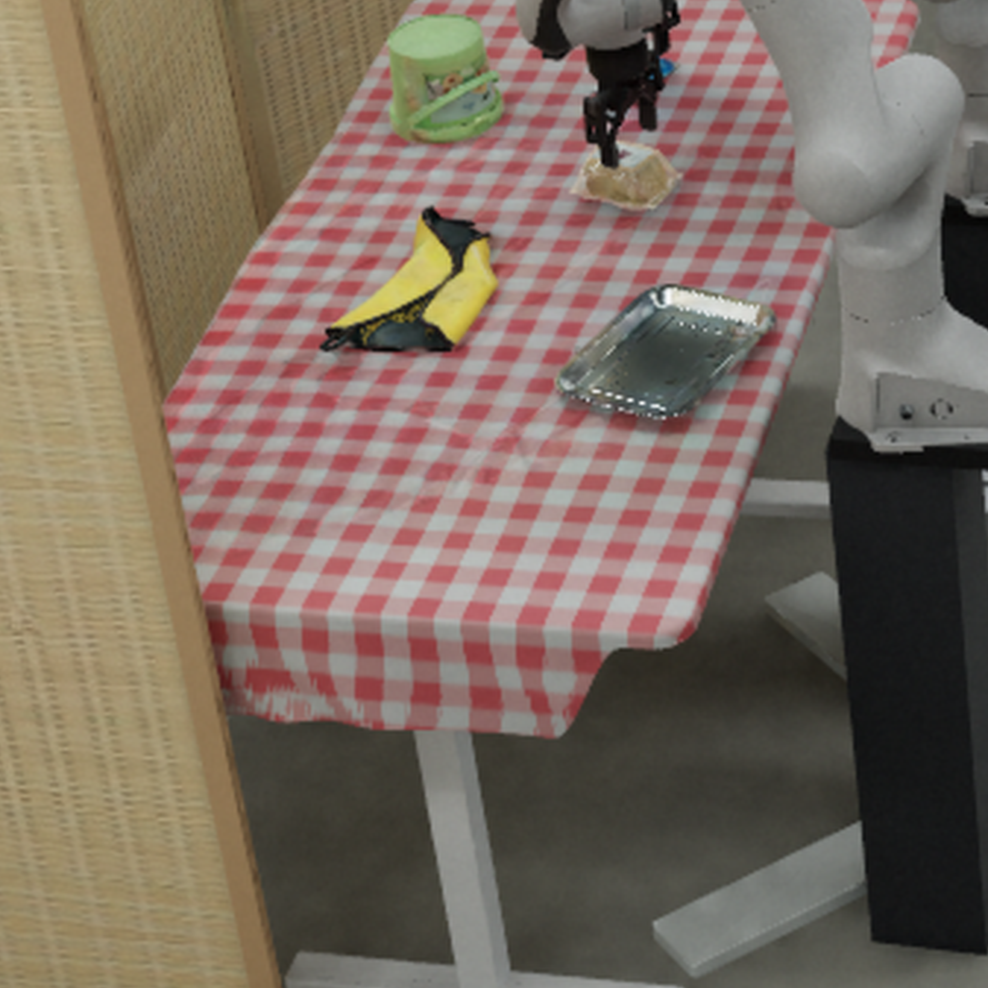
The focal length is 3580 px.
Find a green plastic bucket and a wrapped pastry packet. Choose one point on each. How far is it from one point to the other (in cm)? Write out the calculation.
Green plastic bucket: at (426, 54), depth: about 456.4 cm
Wrapped pastry packet: at (655, 180), depth: about 440.1 cm
Difference across the image: about 33.1 cm
Depth difference = 456.4 - 440.1 = 16.3 cm
Straight-line distance = sqrt(difference across the image^2 + depth difference^2) = sqrt(33.1^2 + 16.3^2) = 36.9 cm
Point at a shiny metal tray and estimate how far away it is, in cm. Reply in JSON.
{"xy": [681, 367], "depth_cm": 407.9}
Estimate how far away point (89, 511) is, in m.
3.742
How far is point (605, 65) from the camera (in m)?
4.245
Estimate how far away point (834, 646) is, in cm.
475.5
